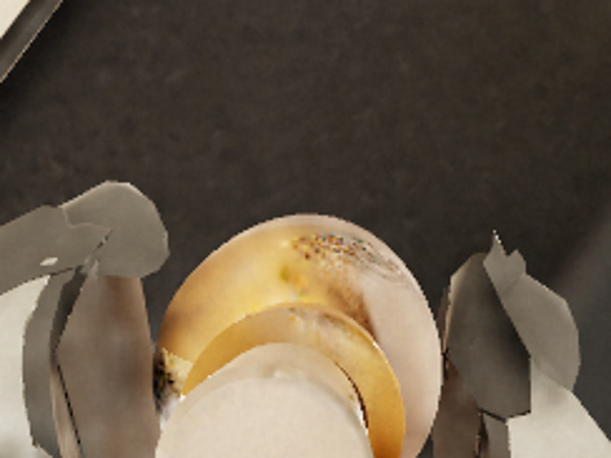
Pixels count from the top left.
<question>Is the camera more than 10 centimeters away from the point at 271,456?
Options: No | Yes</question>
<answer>No</answer>
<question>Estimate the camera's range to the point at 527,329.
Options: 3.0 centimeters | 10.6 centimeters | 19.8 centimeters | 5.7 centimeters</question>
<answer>10.6 centimeters</answer>
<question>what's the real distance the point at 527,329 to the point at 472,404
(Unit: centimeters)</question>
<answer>1.1 centimeters.</answer>
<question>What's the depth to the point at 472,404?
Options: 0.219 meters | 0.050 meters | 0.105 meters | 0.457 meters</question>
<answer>0.105 meters</answer>
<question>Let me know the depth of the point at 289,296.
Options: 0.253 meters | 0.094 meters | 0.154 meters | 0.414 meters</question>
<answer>0.094 meters</answer>
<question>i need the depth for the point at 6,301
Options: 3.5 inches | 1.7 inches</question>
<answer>3.5 inches</answer>
